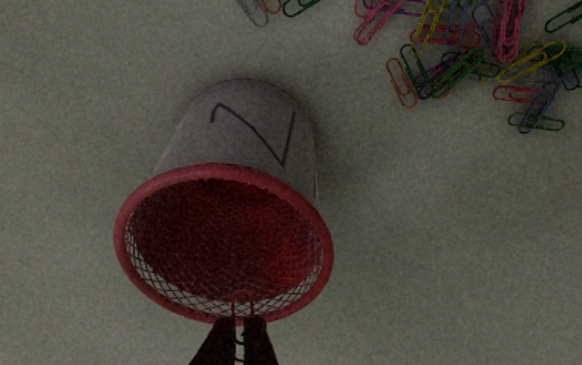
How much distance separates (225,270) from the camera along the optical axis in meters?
0.22

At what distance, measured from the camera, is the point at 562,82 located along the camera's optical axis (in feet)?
0.74

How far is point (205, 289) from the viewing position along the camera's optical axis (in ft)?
0.70

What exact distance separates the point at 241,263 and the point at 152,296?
0.05 metres

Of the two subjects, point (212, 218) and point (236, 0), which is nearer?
point (236, 0)

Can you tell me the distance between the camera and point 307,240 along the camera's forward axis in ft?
0.70

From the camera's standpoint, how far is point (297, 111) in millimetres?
228

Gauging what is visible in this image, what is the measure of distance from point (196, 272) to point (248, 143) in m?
0.08

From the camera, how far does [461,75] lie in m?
0.22

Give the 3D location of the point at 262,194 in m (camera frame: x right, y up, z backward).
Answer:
(-0.019, -0.008, -0.267)

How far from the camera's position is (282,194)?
0.15 meters

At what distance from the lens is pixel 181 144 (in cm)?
18.2

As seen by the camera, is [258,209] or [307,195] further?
[258,209]

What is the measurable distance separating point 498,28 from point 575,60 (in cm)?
4.4

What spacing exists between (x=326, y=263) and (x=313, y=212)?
2.8cm

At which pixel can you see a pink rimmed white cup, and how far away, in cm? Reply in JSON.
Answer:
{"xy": [256, 192], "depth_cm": 26.6}

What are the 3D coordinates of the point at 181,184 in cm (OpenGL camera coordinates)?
(-6.4, -0.2, -24.2)

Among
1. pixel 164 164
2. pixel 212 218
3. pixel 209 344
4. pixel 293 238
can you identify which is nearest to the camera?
pixel 209 344
